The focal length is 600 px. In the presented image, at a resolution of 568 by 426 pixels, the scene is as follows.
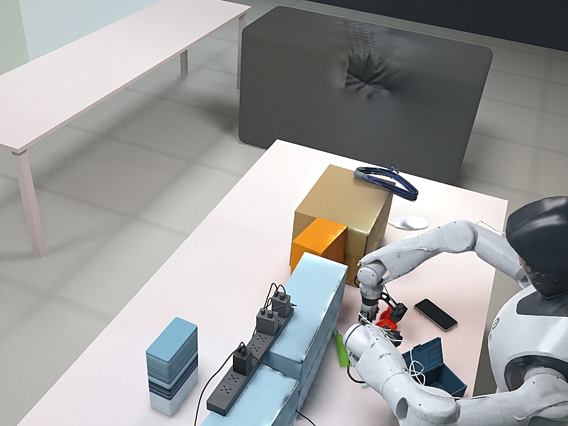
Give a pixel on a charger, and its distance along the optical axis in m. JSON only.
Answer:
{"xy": [269, 320], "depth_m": 1.704}

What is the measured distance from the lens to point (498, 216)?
2855 mm

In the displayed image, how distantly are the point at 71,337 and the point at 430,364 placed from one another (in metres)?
1.890

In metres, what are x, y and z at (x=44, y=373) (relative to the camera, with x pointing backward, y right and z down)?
(-2.840, -1.132, 0.758)

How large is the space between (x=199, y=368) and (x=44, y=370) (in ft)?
4.046

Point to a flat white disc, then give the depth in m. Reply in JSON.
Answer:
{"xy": [407, 221], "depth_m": 2.745}

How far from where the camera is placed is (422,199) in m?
2.927

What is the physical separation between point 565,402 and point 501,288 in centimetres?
237.6

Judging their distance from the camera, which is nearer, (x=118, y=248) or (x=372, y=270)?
(x=372, y=270)

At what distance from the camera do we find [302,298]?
1910mm

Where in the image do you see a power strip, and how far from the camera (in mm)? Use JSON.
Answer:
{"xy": [224, 390], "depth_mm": 1572}

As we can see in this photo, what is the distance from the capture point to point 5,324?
3.065 metres

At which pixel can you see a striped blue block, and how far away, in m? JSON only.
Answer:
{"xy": [167, 394], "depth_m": 1.775}

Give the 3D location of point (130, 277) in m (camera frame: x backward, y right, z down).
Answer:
(-3.415, -0.873, 0.367)

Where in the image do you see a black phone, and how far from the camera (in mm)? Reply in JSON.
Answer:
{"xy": [443, 324], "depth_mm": 2235}

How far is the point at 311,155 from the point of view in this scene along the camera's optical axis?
3.189 metres

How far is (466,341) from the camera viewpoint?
2187 mm

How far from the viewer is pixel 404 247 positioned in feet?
6.277

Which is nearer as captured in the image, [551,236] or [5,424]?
[551,236]

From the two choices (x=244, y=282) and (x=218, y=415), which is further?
(x=244, y=282)

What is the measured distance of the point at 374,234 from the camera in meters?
2.377

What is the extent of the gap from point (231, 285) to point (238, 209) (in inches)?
19.98
